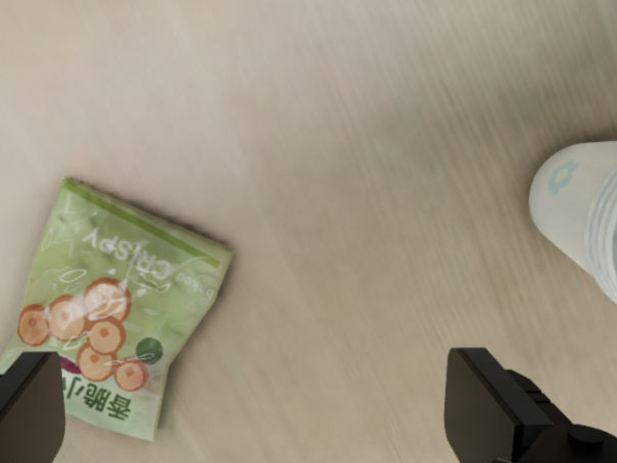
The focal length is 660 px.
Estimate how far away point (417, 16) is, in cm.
31.7
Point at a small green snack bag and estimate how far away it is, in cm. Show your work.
Location: (122, 262)
Endpoints: (28, 279), (183, 345)
Span in pixels = √((183 - 28)² + (345 - 279)²) = 168 px
Real span ≈ 8.4 cm
Depth = focal length × real span / span in pixels = 660 × 8.4 / 168 = 33.0 cm
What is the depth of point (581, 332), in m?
0.35
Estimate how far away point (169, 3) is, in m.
0.32
